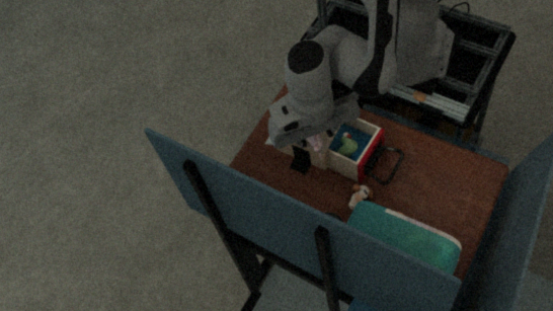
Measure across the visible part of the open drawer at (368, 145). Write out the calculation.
True size ≈ 13.7 cm
Opposite edges: (352, 179), (378, 127)
Size in the image = √((378 - 352)² + (179 - 127)²) = 58 px
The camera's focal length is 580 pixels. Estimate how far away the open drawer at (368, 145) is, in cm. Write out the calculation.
Distance from the camera = focal length · true size / size in the image = 580 · 13.7 / 58 = 137.0 cm
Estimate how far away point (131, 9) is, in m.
2.790
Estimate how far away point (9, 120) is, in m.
2.513
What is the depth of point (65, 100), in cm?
252.6
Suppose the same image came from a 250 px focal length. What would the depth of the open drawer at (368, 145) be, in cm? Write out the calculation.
Distance from the camera = focal length · true size / size in the image = 250 · 13.7 / 58 = 59.1 cm
